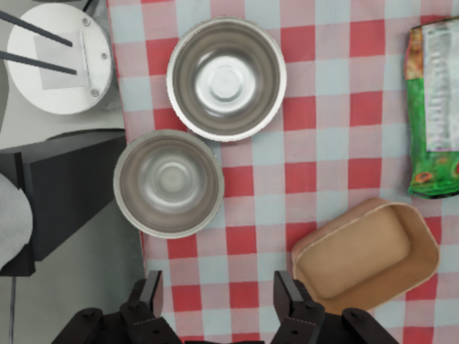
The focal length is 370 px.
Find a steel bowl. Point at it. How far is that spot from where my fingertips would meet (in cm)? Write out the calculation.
Where the fingertips would meet: at (218, 286), depth ≈ 20.9 cm
Steel bowl: at (183, 179), depth ≈ 48.0 cm
Forward = object depth - fingertip depth = 48.0 - 20.9 = 27.1 cm
Right of the fingertips ≈ -3.6 cm
Down from the fingertips ≈ -7.4 cm
Distance = √(forward² + right² + down²) = √(27.1² + (-3.6)² + (-7.4)²) = 28.3 cm
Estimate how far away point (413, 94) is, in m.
0.427
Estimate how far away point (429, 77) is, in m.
0.422
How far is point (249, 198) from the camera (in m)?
0.484
